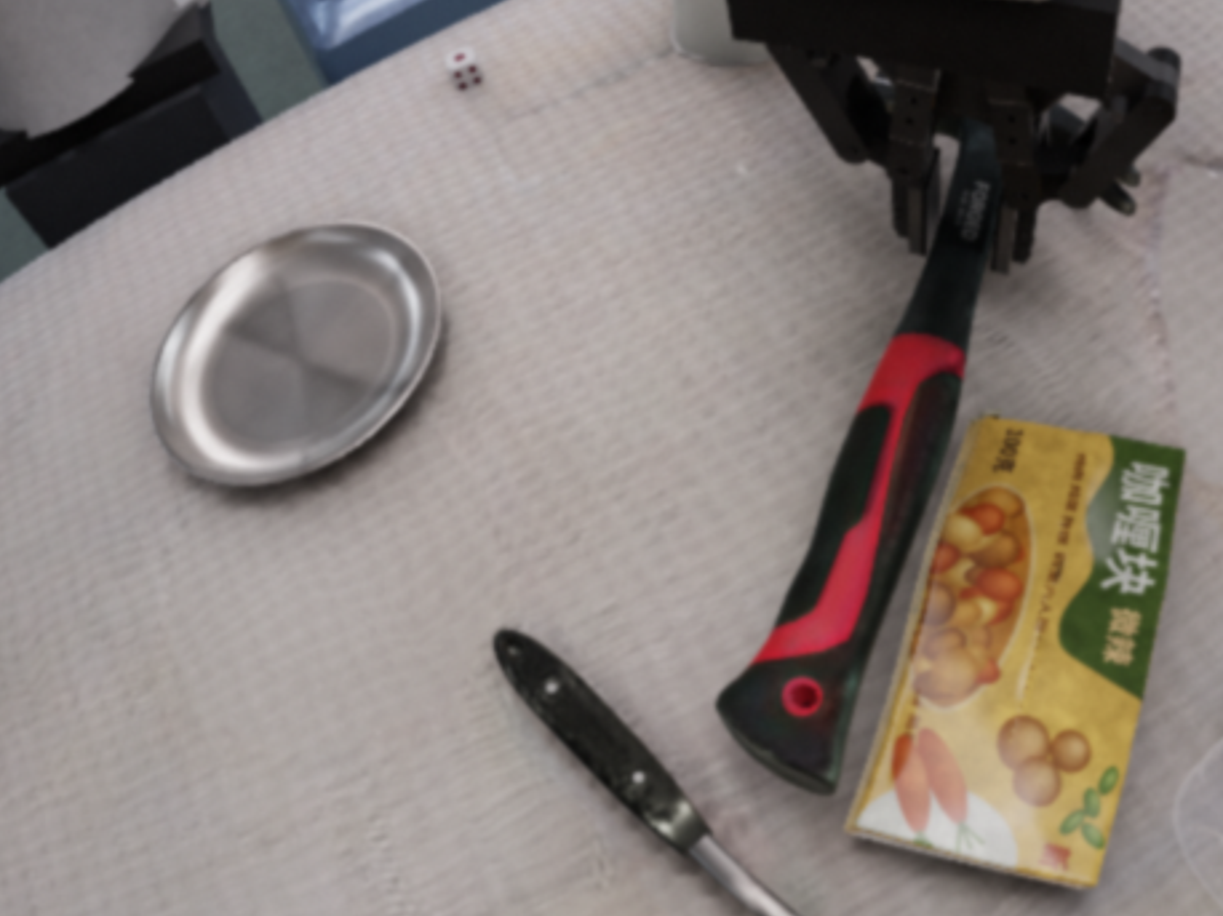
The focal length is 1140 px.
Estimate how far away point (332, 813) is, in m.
0.363
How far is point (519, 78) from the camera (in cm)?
55.5
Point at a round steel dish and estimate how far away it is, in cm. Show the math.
Position in the image: (305, 297)
Edges: (180, 467), (408, 239)
Size in the image = √((408 - 180)² + (467 - 239)²) = 322 px
True size ≈ 13.9 cm
Depth = focal length · true size / size in the image = 1140 · 13.9 / 322 = 49.2 cm
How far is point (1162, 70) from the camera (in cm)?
29.9
